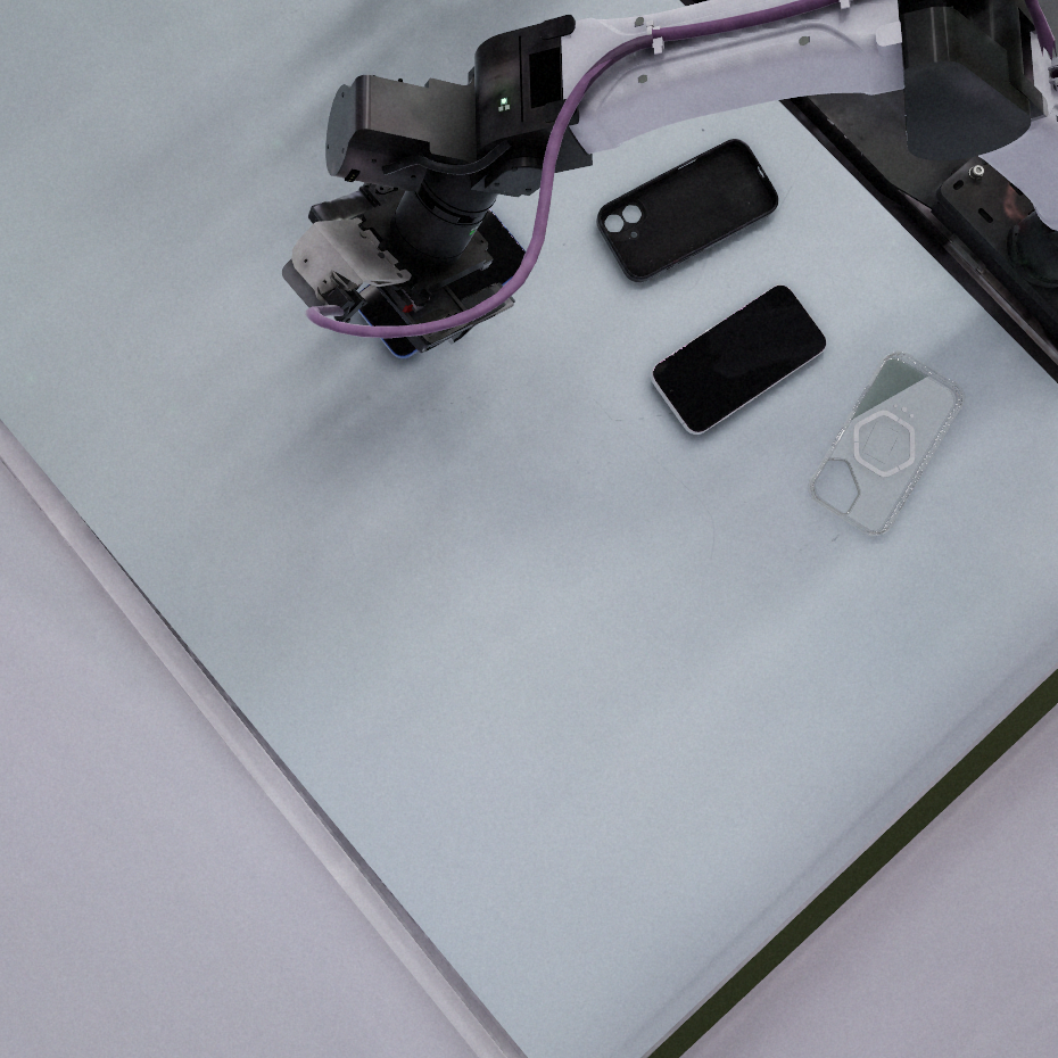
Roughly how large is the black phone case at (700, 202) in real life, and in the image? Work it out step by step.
Actual span ≈ 15.5 cm
Opposite edges: (610, 250), (763, 169)
Apparent span = sqrt((763 - 610)^2 + (250 - 169)^2) = 173 px
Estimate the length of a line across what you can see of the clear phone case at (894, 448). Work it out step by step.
Actual span ≈ 7.8 cm
Opposite edges: (846, 419), (926, 467)
Apparent span = sqrt((926 - 846)^2 + (467 - 419)^2) = 93 px
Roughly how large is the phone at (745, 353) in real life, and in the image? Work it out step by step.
Actual span ≈ 14.8 cm
Opposite edges: (669, 406), (807, 312)
Apparent span = sqrt((807 - 669)^2 + (406 - 312)^2) = 167 px
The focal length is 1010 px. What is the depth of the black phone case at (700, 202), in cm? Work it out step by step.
Distance from the camera = focal length * actual span / apparent span = 1010 * 15.5 / 173 = 90.5 cm
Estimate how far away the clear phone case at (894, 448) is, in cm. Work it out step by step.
Distance from the camera = focal length * actual span / apparent span = 1010 * 7.8 / 93 = 84.7 cm
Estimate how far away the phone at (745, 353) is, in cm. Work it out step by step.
Distance from the camera = focal length * actual span / apparent span = 1010 * 14.8 / 167 = 89.5 cm
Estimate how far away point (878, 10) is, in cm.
51.1
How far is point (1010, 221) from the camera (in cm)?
86.3
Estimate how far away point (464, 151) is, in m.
0.635
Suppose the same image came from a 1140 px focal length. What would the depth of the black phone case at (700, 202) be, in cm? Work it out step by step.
Distance from the camera = focal length * actual span / apparent span = 1140 * 15.5 / 173 = 102.1 cm
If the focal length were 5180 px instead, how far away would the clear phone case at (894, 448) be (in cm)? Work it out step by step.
Distance from the camera = focal length * actual span / apparent span = 5180 * 7.8 / 93 = 434.5 cm
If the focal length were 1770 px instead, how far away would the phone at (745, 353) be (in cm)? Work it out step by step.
Distance from the camera = focal length * actual span / apparent span = 1770 * 14.8 / 167 = 156.9 cm
